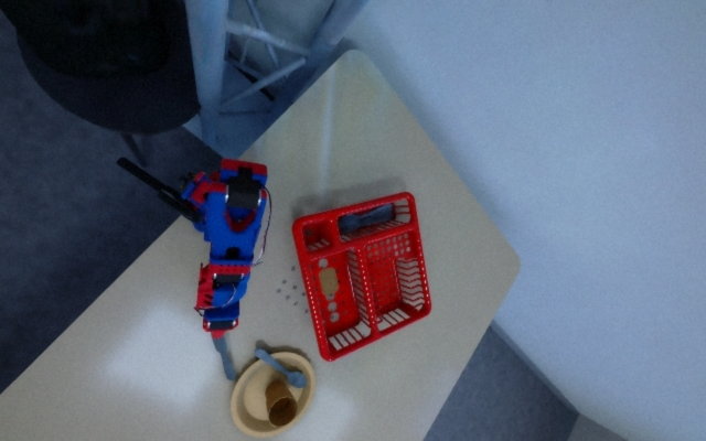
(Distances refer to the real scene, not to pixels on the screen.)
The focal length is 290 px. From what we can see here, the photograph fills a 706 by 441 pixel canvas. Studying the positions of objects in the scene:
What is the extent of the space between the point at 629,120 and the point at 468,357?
666 mm

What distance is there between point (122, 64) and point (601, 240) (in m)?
1.119

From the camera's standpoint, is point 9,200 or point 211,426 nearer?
point 211,426

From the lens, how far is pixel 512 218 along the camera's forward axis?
2.970 feet

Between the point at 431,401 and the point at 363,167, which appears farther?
the point at 431,401

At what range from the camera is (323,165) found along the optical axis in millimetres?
612

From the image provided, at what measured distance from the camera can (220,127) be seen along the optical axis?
46.40 inches

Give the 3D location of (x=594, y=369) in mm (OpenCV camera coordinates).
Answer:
(1196, 742, 1451)

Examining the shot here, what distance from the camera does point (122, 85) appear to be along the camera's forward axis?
0.638 meters

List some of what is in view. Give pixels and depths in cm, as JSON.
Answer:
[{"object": "red dish rack", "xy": [321, 230], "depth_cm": 60.2}, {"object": "grey knife", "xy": [220, 342], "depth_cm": 50.6}, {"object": "spoon", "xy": [298, 377], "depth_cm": 60.3}, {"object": "tan plate", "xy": [249, 412], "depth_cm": 56.6}, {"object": "light brown cup", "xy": [285, 405], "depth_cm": 56.7}]

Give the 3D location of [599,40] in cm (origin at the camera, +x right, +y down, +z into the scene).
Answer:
(36.5, -26.7, 43.3)

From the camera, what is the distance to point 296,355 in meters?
0.590

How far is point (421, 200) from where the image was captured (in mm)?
729

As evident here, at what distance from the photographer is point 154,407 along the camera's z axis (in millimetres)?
500

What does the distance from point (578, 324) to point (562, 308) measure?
11.2 cm

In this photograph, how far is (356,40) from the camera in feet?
2.401

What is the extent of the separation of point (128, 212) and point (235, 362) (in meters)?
0.845

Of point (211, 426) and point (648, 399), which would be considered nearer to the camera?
point (211, 426)
